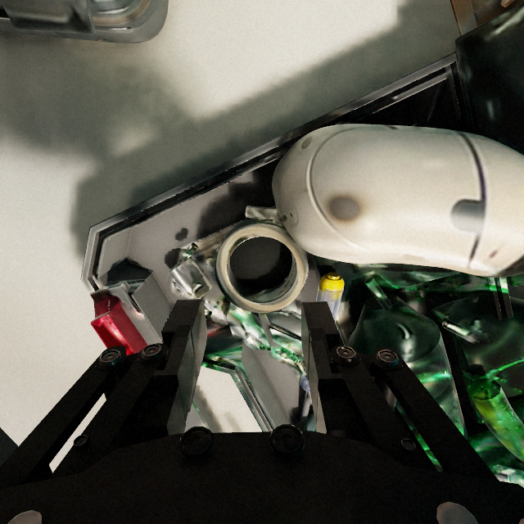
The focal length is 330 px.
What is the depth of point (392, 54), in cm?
18.1
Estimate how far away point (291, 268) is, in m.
0.195
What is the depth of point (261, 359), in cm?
22.6
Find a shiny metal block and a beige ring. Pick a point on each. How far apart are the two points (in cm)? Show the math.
Shiny metal block: at (187, 279), depth ≈ 19.2 cm
Beige ring: at (264, 302), depth ≈ 18.2 cm
Gap in the image plane ≈ 4.6 cm
Depth gap = 19.2 - 18.2 = 1.0 cm
Distance = √(gap in the image plane² + depth gap²) = √(4.6² + 1.0²) = 4.7 cm
